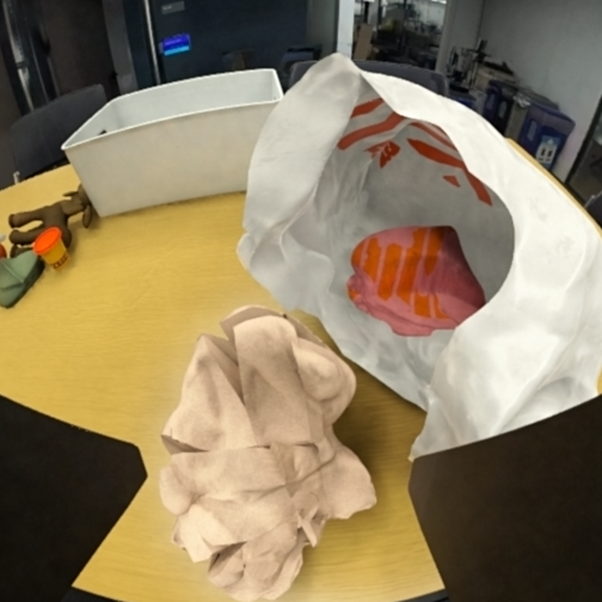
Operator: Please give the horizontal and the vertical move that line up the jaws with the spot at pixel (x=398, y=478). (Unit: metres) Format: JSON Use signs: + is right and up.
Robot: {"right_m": 0.086, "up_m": -0.151}
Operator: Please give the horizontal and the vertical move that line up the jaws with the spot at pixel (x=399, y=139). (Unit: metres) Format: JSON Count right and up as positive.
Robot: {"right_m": 0.125, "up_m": 0.205}
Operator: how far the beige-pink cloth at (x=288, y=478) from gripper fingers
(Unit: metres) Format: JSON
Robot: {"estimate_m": 0.132}
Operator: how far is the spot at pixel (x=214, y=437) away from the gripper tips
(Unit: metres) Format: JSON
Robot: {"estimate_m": 0.142}
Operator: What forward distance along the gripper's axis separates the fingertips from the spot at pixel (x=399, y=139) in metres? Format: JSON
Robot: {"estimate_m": 0.368}
